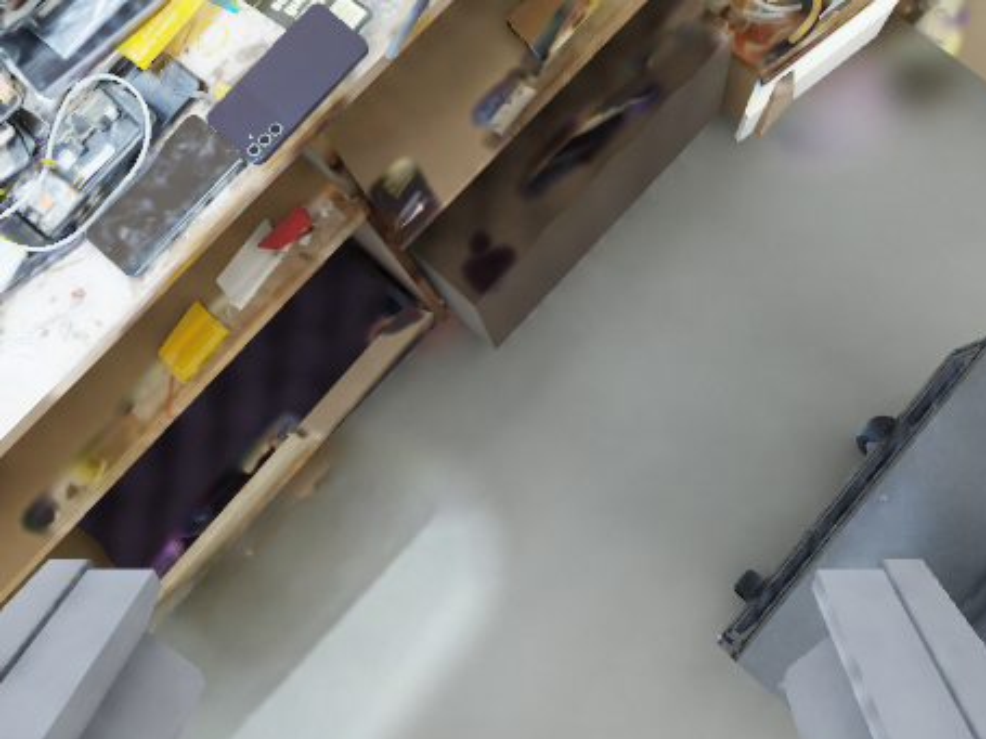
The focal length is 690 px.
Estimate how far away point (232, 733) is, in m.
1.28
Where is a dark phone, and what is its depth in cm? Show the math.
Pixel: (269, 92)
Opposite edges: (228, 142), (343, 21)
Size in pixels = sqrt((343 - 228)**2 + (142 - 21)**2) = 167 px
Physical size ~ 15.7 cm
Depth = focal length * physical size / size in pixels = 690 * 15.7 / 167 = 64.9 cm
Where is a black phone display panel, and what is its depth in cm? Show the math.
Pixel: (200, 167)
Opposite edges: (108, 257), (220, 136)
Size in pixels = sqrt((220 - 108)**2 + (257 - 136)**2) = 165 px
Physical size ~ 15.3 cm
Depth = focal length * physical size / size in pixels = 690 * 15.3 / 165 = 64.0 cm
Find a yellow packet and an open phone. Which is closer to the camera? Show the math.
Yellow packet: pixel (206, 332), depth ~ 80.1 cm
Open phone: pixel (79, 176), depth ~ 63.4 cm
Compare the depths: 63.4 < 80.1
Closer: open phone
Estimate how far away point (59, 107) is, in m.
0.64
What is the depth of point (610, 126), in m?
1.15
